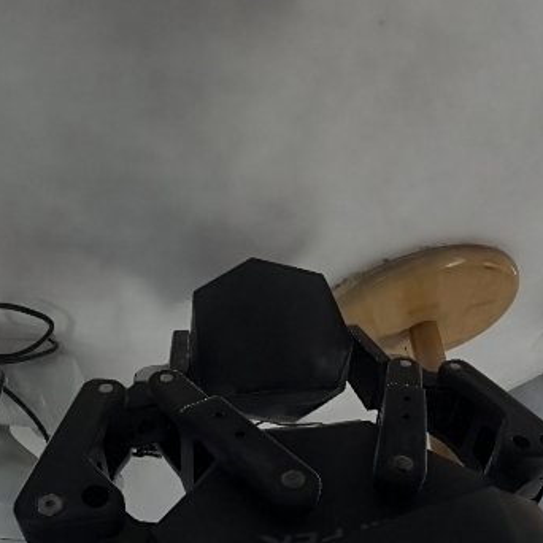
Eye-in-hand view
Out of the spot at (x=169, y=258) and the black faceted block seen at (x=272, y=361), which is closer in? Reply in plain English.
The black faceted block seen at (x=272, y=361) is the nearer one.
Out of the spot at (x=188, y=289) and the spot at (x=7, y=65), which is closer in? Reply in plain English.
The spot at (x=7, y=65) is the nearer one.
Out of the spot at (x=337, y=450) and the spot at (x=446, y=377), which is closer in? Reply in plain English.
The spot at (x=337, y=450) is the nearer one.
Let me know whether the spot at (x=488, y=10) is farther from the camera than 8.2 inches. Reply YES or NO.
NO
Tell me the distance from the viewpoint to the spot at (x=308, y=284). Reply in plain English.
It's roughly 5.6 inches from the lens.
